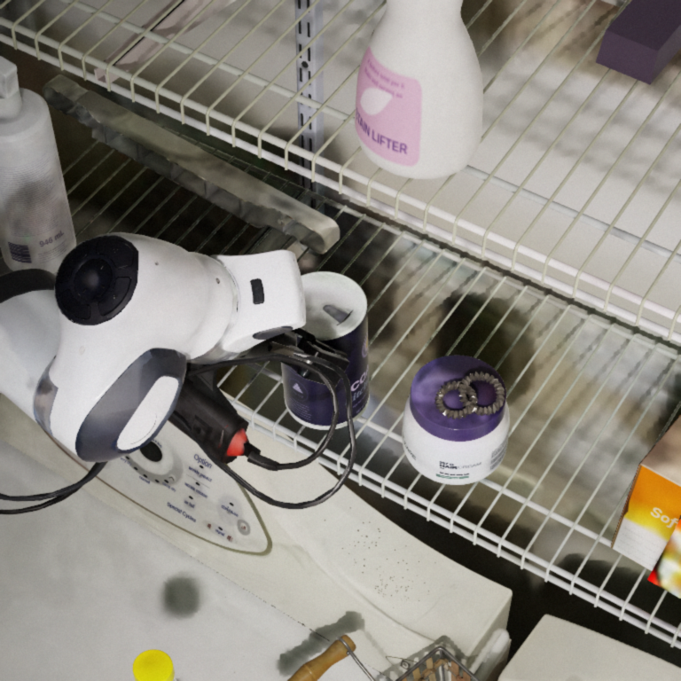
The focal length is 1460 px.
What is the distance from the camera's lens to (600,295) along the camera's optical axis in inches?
61.15

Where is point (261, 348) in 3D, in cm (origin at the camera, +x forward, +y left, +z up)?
(123.7, 6.7, -0.6)

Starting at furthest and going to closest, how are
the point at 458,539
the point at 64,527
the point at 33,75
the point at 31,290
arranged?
the point at 458,539 → the point at 33,75 → the point at 64,527 → the point at 31,290

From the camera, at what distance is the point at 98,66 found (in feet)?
3.977

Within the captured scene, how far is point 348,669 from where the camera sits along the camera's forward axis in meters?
1.613

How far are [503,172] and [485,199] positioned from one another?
0.050 metres

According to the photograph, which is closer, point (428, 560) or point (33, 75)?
point (428, 560)

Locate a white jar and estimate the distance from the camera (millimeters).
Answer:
[476,461], 1364 millimeters

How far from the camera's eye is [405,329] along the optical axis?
5.847ft

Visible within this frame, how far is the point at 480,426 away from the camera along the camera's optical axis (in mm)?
1335

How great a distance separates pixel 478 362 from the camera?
4.538 feet

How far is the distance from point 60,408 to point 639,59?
53.2 centimetres

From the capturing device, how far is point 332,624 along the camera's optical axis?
162.2cm

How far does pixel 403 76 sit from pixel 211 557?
2.615ft

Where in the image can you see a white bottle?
(438, 136)

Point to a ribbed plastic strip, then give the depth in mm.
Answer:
(238, 183), 1616 mm

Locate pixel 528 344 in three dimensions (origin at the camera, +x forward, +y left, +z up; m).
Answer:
(1.674, -0.215, -0.005)

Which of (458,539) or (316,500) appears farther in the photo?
(458,539)

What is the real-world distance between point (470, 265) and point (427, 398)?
0.273m

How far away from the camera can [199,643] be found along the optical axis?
163.6cm
